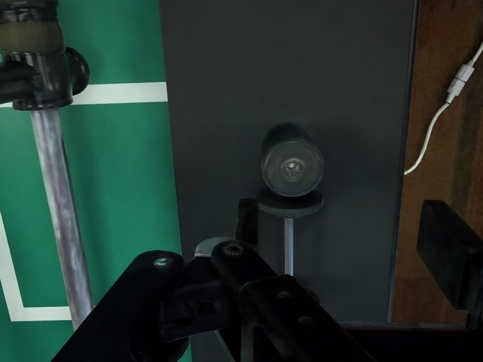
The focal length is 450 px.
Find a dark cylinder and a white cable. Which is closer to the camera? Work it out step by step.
Dark cylinder: at (289, 168), depth ≈ 19.2 cm
White cable: at (465, 71), depth ≈ 102.3 cm
Compare the depths: 19.2 < 102.3
Closer to the camera: dark cylinder
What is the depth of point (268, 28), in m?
0.203
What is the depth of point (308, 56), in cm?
20.7
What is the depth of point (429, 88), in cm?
105.8
